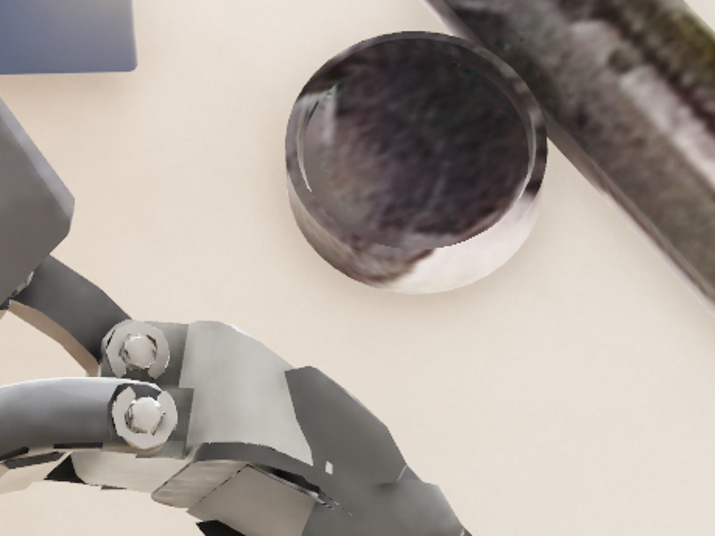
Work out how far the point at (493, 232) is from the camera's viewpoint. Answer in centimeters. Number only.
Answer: 62.6
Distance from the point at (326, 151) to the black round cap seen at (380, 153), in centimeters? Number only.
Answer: 0.9
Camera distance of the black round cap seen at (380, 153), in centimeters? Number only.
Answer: 63.7
